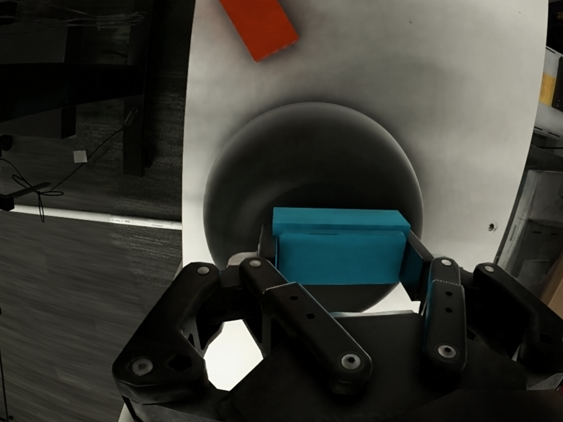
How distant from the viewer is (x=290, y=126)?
191mm

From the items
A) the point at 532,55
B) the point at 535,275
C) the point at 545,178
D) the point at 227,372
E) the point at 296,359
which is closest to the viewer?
the point at 296,359

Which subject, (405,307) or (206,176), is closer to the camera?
(206,176)

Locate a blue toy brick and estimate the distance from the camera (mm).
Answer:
(366, 239), 142 mm

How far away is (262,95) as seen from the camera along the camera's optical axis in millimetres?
224

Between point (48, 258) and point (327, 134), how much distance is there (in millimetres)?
1563

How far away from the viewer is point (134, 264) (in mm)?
1252

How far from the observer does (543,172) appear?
72.6 centimetres

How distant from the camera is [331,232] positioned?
0.142m

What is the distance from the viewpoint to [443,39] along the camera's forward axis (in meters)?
0.205

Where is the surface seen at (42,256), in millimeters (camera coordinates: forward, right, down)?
(1246, -1122, 215)

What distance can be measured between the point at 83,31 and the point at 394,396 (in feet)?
4.294

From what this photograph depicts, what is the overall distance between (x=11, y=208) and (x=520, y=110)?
1.898ft

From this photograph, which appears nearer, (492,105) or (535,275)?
(492,105)

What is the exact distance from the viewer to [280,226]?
0.144 m

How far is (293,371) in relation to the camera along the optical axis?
0.073 m

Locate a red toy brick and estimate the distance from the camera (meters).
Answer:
(254, 15), 0.181 meters

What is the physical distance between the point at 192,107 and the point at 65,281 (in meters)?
1.492

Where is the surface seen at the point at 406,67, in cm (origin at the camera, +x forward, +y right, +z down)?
(21.4, 9.2, -10.6)
